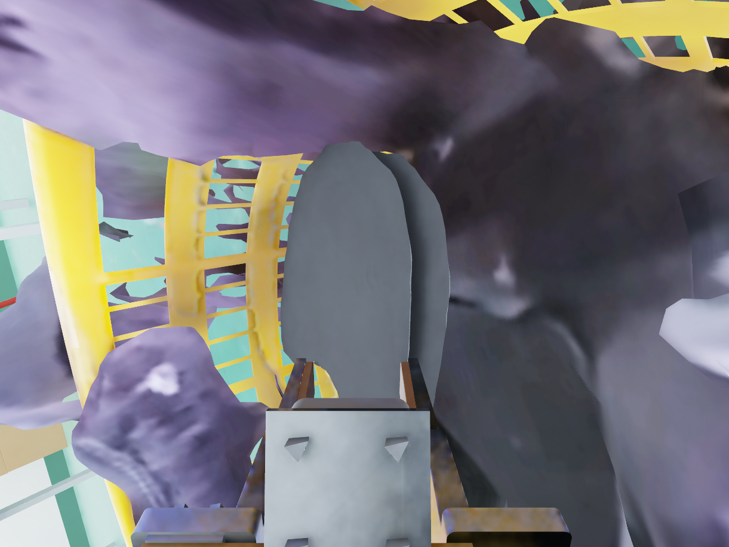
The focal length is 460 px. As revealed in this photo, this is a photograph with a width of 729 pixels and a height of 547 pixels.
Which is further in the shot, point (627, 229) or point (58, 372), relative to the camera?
point (58, 372)

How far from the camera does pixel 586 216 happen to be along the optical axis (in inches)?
6.70

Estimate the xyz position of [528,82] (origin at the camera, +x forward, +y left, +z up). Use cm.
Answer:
(21.0, -7.6, 8.8)

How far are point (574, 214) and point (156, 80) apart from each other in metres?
0.170

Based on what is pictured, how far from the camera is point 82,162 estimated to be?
0.736 ft

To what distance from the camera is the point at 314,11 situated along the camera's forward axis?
167 mm

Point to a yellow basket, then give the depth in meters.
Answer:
(75, 264), 0.258 meters

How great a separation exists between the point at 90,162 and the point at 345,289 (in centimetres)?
14.2

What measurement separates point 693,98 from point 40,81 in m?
0.234

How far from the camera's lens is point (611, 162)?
0.548ft

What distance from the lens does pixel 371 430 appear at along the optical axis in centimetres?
7.5

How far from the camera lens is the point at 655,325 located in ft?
0.465

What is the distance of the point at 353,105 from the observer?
0.228 metres

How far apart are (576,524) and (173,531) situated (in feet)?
0.521

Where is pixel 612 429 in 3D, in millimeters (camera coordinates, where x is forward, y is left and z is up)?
(152, -82, -51)

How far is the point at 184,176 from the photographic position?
0.257 metres

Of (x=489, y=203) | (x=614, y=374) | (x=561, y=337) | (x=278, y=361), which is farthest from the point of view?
(x=278, y=361)

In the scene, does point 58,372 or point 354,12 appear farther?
point 58,372
